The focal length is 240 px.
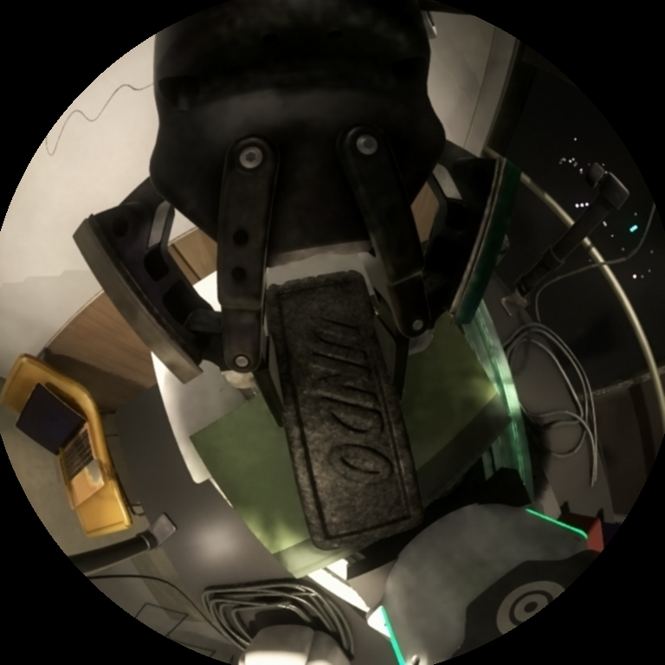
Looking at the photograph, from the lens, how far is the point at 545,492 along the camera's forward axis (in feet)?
0.546

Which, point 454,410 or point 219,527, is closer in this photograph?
point 454,410

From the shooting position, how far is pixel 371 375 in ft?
0.325

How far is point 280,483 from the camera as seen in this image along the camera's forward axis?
13.4cm

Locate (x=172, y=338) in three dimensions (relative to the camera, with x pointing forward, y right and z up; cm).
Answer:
(5.9, -4.7, -0.2)

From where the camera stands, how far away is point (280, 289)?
0.110 m

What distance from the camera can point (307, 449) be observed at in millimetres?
88

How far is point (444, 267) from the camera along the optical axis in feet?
0.305

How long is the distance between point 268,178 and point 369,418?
0.292 feet

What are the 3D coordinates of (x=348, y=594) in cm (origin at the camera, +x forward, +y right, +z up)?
(12.1, 1.4, -23.6)

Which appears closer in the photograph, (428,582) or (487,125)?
(428,582)

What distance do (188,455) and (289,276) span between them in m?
0.203

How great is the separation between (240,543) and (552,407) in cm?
43.0

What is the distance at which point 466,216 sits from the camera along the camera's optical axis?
0.077 meters

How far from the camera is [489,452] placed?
7.41 inches

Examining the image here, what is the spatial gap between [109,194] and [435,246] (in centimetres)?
54.6

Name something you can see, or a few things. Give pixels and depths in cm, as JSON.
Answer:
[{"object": "yellow chair", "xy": [76, 393], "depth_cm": 40.3}, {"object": "dark grey block", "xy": [320, 330], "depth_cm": 10.5}, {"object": "cable coil", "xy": [265, 586], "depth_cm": 14.9}, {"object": "laptop", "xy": [81, 428], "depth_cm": 40.3}]
